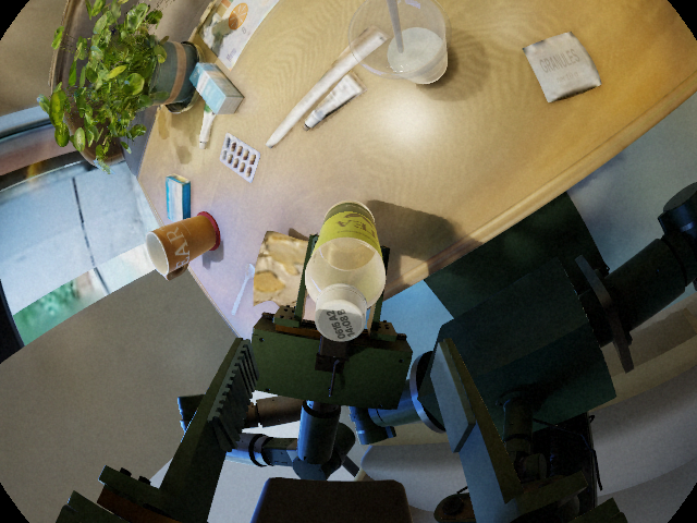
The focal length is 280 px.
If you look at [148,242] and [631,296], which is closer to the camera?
[631,296]

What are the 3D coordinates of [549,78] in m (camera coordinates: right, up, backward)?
(0.219, 0.199, -0.210)

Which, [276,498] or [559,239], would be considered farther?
[559,239]

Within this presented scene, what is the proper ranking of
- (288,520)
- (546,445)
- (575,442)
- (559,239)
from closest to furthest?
(288,520), (575,442), (546,445), (559,239)

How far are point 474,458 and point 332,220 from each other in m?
0.23

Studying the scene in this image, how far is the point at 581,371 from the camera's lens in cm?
25.7

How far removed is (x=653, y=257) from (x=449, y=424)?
1.301ft

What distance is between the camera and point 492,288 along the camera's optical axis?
0.78 m

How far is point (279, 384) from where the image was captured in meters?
0.26

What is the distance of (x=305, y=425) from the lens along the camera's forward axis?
27.2cm

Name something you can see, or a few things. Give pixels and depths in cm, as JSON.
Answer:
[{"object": "paper packet", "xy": [555, 68], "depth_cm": 20.0}, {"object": "green potted plant", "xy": [138, 80], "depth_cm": 27.9}, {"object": "white printed paper leaflet", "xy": [234, 24], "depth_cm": 33.7}]

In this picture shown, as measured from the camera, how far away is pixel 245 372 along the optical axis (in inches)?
4.48

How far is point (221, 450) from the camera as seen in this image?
0.08 metres

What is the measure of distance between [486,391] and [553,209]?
559 millimetres

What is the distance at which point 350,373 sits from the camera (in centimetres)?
25.8

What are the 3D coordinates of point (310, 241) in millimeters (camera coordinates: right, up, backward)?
(-33, 18, -249)

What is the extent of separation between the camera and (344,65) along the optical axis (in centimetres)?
30.7

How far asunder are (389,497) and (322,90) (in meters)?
0.40
